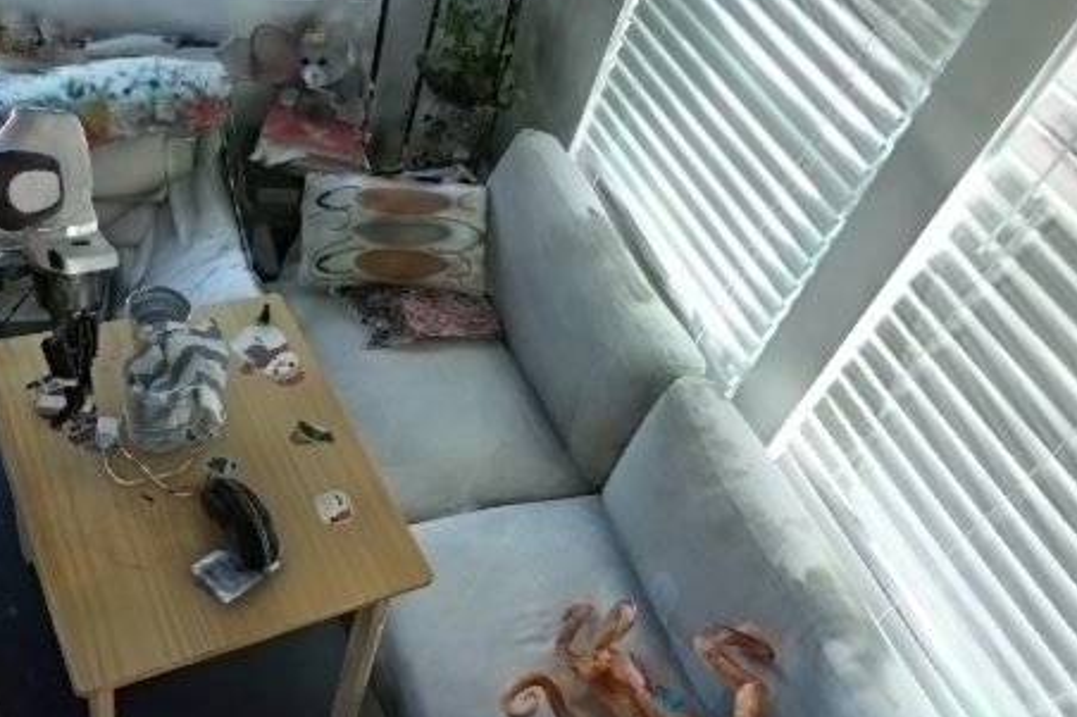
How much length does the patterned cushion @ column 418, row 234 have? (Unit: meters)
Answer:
0.5 metres.
